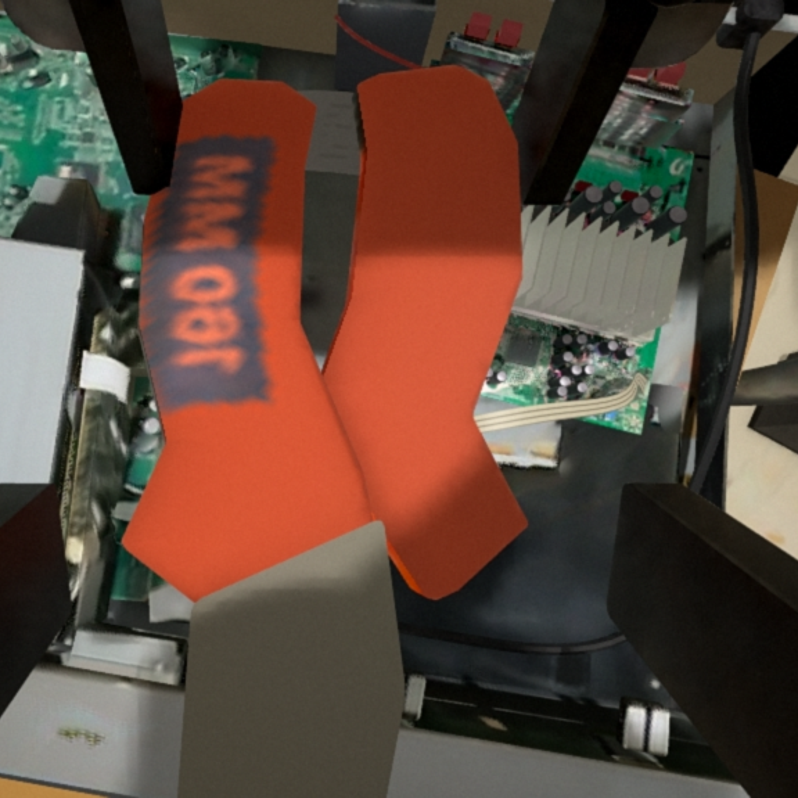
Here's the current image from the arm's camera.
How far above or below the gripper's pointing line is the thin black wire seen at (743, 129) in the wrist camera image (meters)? 0.093 m up
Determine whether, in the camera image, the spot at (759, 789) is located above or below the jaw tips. below
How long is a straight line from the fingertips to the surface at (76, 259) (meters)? ~0.177 m
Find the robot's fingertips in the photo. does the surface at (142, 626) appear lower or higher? lower
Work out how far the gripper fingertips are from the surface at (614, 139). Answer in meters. ~0.262 m
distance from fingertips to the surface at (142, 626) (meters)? ~0.189 m
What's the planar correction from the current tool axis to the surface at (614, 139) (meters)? 0.136 m right, 0.097 m up
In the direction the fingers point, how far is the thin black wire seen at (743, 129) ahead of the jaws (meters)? ~0.159 m
